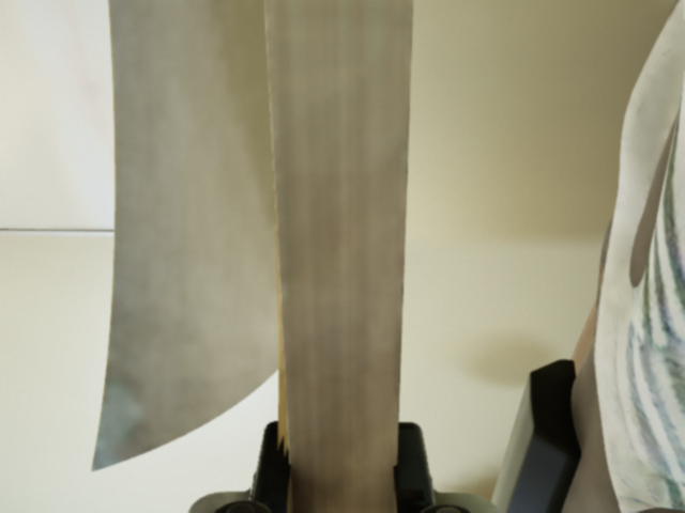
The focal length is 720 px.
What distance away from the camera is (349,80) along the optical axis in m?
0.113

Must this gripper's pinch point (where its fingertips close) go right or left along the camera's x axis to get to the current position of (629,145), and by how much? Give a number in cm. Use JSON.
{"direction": "right", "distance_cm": 10.7}

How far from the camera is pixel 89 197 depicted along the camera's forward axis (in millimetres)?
1667

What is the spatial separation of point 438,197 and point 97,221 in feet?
2.679

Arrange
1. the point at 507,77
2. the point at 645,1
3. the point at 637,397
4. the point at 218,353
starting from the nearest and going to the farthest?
the point at 218,353, the point at 637,397, the point at 645,1, the point at 507,77

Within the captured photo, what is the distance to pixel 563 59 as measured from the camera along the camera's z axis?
4.671 ft

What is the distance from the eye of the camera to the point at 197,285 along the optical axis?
0.528 feet

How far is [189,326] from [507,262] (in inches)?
69.05

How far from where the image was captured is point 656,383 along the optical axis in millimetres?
238

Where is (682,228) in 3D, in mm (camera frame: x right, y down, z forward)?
(101, -8, 213)

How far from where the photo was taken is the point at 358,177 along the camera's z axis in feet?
0.396

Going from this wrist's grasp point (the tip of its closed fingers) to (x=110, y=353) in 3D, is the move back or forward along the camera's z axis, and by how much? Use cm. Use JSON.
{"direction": "back", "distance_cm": 2.6}

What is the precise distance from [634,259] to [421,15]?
1.181 m

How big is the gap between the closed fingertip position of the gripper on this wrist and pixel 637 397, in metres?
0.129

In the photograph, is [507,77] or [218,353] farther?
[507,77]

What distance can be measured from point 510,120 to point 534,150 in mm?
106

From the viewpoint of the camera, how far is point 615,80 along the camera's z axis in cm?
146.0

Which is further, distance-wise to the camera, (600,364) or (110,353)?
(600,364)

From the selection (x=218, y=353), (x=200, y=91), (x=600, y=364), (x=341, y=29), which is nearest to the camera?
(x=341, y=29)

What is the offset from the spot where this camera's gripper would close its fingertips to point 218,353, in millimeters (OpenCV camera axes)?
(-32, -25, 8)

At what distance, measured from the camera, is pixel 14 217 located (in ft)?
5.624

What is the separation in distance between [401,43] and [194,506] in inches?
3.71

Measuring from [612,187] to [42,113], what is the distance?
1.275 m

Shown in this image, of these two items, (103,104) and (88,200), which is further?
(88,200)

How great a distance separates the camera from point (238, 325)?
7.26 inches

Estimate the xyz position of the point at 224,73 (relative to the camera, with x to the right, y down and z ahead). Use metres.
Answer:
(-0.024, -0.037, 0.145)

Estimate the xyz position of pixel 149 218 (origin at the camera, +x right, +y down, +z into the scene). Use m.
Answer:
(-0.037, -0.007, 0.138)
